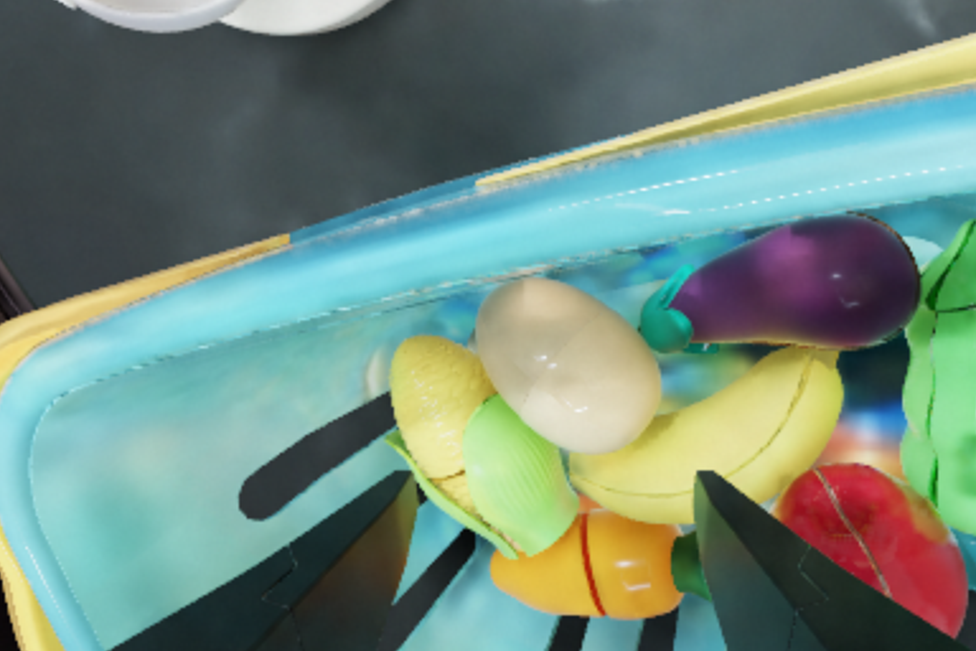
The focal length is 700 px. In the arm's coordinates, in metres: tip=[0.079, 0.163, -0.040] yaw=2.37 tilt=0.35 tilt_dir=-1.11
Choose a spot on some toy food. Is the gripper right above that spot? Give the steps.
Toy food: pixel (613, 405)
Where the gripper would land: (607, 396)
Gap right in the image ~ 0.002 m
Gap up in the image ~ -0.002 m
Image right, in the arm's axes = (cos(yaw), sin(yaw)) = (cos(2.37), sin(2.37)) = (-0.717, 0.697)
Image up, in the arm's axes = (-sin(yaw), cos(yaw)) = (-0.697, -0.717)
Move = gap right * image right + gap up * image up = 0.002 * (-0.717, 0.697) + (-0.002) * (-0.697, -0.717) = (0.000, 0.003) m
New position = tip + move = (0.079, 0.163) + (0.000, 0.003) = (0.079, 0.166) m
Distance to move = sqrt(0.000**2 + 0.003**2) = 0.003 m
Lined up (within 0.02 m)? 0.003 < 0.02, so yes
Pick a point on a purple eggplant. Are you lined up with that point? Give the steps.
Purple eggplant: pixel (710, 306)
Where the gripper would land: (607, 396)
Gap right in the image ~ 0.024 m
Gap up in the image ~ 0.024 m
Image right, in the arm's axes = (cos(yaw), sin(yaw)) = (cos(2.37), sin(2.37)) = (-0.717, 0.697)
Image up, in the arm's axes = (-sin(yaw), cos(yaw)) = (-0.697, -0.717)
Move = gap right * image right + gap up * image up = 0.024 * (-0.717, 0.697) + 0.024 * (-0.697, -0.717) = (-0.034, 0.000) m
New position = tip + move = (0.079, 0.163) + (-0.034, 0.000) = (0.045, 0.163) m
Distance to move = sqrt((-0.034)**2 + 0.000**2) = 0.034 m
Lined up (within 0.02 m)? 0.034 >= 0.02, so no
